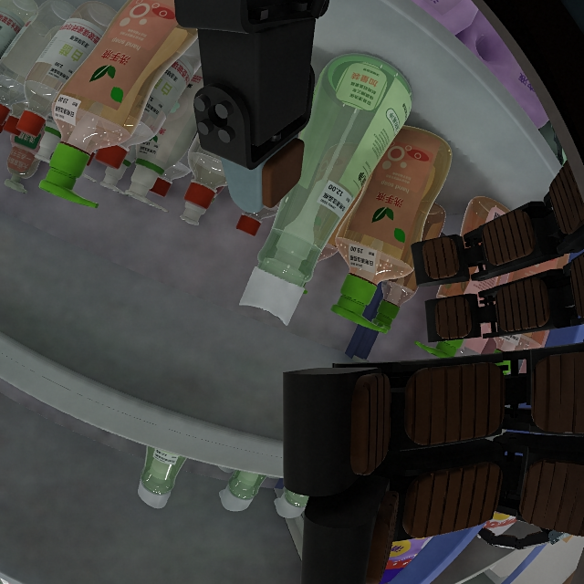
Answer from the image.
From the camera, how far is the green bottle at column 351, row 93?
Options: 8.9 centimeters | 39.4 centimeters | 82.9 centimeters | 18.7 centimeters
Answer: 18.7 centimeters
The spot at column 215, row 259 from the green bottle at column 351, row 93, distance?
Options: 33.1 centimeters | 59.5 centimeters
Answer: 33.1 centimeters
What's the depth to the orange pump bottle at column 123, row 95?
Options: 16.7 centimeters | 50.1 centimeters | 9.6 centimeters | 28.9 centimeters
Answer: 16.7 centimeters
How far from the camera would you say the spot at column 405, row 17 is?
Options: 7.0 centimeters | 13.2 centimeters
Answer: 13.2 centimeters
Depth estimate for the spot at column 215, row 259, please.
Options: 99.7 centimeters | 45.7 centimeters | 217.3 centimeters
Answer: 45.7 centimeters
How far is the spot at column 79, row 363 from where the picture was taken?
Options: 12.5 centimeters | 33.3 centimeters | 20.4 centimeters | 7.7 centimeters
Answer: 12.5 centimeters
